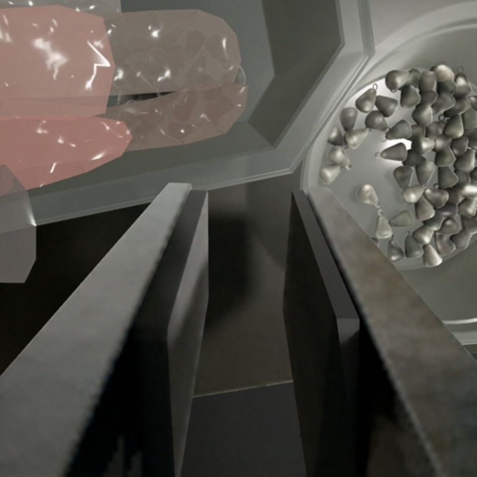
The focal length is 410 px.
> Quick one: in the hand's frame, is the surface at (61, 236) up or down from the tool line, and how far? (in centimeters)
Down by 5.4 cm.
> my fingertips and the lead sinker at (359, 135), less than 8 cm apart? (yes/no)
No.
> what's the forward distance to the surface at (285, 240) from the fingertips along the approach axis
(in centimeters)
Around 12.7 cm.
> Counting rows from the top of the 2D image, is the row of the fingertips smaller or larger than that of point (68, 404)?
Smaller.
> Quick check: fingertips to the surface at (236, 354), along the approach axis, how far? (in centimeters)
Around 11.5 cm.
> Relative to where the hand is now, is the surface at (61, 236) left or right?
Left.
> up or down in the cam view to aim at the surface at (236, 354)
Down.
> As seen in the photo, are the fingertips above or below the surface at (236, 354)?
Above.
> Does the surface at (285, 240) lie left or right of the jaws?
Right.
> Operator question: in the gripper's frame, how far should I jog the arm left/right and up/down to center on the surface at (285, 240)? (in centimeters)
Right by 2.1 cm; down by 5.4 cm.
